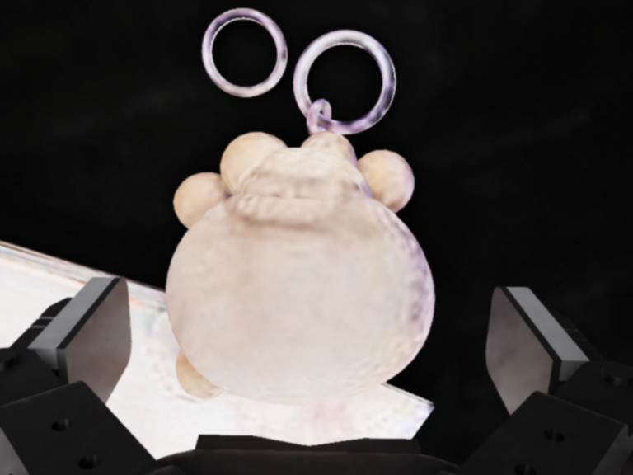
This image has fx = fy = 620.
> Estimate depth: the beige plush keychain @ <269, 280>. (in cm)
About 14cm.
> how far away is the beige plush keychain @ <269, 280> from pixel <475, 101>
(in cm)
Roughly 8cm in a straight line.
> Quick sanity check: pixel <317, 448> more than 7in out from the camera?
no
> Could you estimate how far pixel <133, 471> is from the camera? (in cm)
About 7cm.
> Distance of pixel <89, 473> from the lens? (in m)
Roughly 0.07m from the viewpoint.
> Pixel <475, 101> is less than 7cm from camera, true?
no
